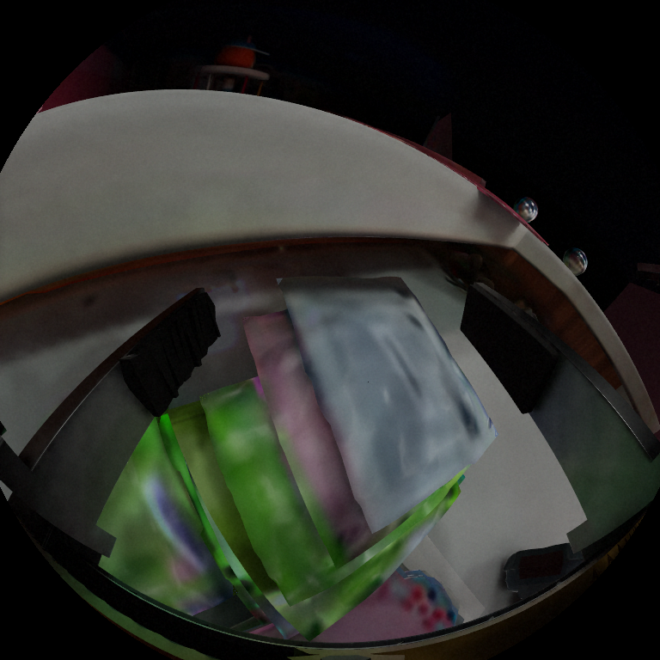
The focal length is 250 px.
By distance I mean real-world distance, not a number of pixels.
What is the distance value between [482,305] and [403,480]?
0.064 m

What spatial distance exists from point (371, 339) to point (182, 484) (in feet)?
0.361

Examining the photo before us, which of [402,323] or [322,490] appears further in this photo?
[402,323]

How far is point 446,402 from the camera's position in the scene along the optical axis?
0.094m

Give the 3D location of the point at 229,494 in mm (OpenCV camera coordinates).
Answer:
(-35, 58, 71)

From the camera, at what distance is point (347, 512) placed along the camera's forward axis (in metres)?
0.065

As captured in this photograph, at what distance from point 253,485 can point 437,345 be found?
10.7 centimetres

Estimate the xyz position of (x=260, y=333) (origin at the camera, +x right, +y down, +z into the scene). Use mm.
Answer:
(-29, 2, 104)

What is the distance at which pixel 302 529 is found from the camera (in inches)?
2.47

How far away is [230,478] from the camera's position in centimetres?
6.9

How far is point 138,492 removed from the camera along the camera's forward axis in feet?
0.237

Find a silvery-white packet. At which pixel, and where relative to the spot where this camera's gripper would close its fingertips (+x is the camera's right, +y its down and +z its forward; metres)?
(394, 427), offset (0.018, 0.040, -0.011)

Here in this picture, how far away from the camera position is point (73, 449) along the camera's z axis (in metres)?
0.026

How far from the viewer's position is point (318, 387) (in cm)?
8.7

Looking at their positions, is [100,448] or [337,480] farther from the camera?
[337,480]

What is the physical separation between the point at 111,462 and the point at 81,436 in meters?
0.011

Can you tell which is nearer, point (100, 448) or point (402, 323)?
point (100, 448)

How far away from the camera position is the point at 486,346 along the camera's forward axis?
7.1cm
